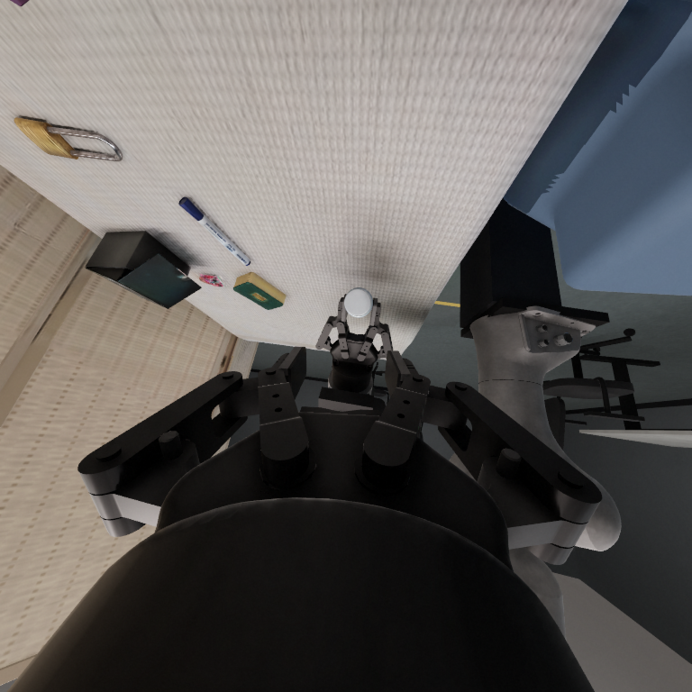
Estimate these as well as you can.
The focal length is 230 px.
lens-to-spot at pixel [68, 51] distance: 210 millimetres
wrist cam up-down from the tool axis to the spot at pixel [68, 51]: 246 millimetres up
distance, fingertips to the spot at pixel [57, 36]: 385 millimetres
